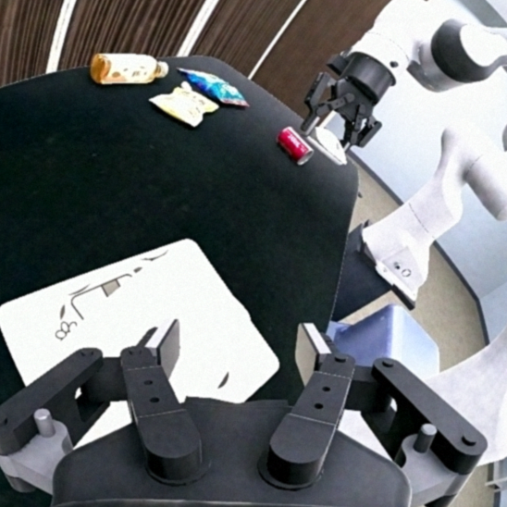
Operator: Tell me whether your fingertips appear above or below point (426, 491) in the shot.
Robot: Above
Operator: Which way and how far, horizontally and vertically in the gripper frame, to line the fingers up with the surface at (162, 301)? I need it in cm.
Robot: Left by 7.1 cm, down by 1.6 cm
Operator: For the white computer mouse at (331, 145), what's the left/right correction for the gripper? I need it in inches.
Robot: Right by 5.1 in
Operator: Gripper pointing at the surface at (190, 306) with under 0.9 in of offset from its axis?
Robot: No
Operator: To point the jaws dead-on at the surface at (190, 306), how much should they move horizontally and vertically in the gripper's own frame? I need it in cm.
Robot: Left by 4.7 cm, down by 2.4 cm
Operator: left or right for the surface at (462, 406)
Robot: Right
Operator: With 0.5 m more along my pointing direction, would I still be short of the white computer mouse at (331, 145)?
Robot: No
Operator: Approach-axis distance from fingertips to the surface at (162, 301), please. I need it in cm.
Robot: About 11.3 cm
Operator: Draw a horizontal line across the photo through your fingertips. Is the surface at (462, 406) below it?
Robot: Yes
